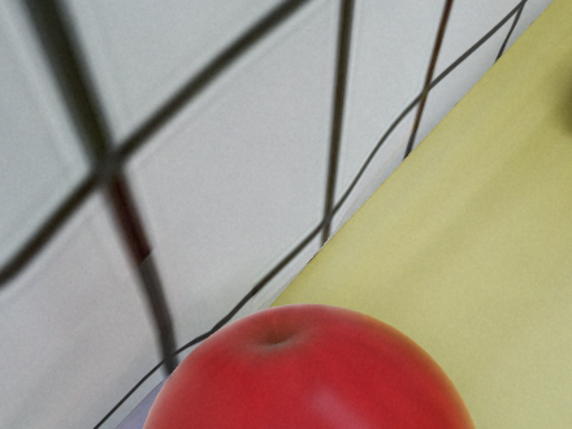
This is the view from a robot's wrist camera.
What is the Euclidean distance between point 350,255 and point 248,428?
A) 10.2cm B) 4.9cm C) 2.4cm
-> A
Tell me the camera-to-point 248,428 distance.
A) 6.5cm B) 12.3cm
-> B
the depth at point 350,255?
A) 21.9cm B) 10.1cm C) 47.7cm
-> A
